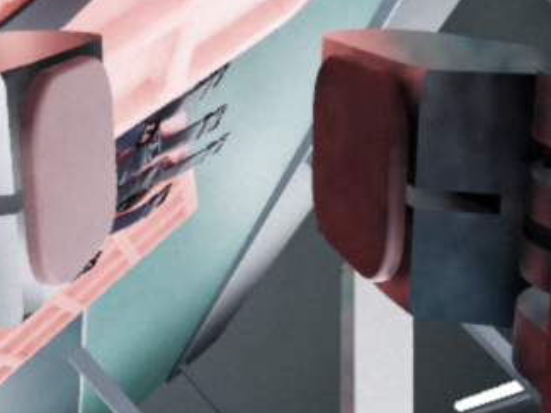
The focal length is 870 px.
(1) How much is the distance from the point at (22, 85) to the dark watch at (119, 198)? Reply in plain English.
Solution: Around 545 millimetres.
(2) What is the true 3D distance from the point at (517, 135) to the point at (529, 53)? Reply in plain English.
Solution: Roughly 20 millimetres.
(3) If I'm looking through this camera, how far away is the dark watch at (119, 198)? Reply in plain English.
Solution: 646 millimetres from the camera.
(4) Is the camera closer to the point at (177, 206) than to the point at (550, 209)? Yes or no?
Solution: no
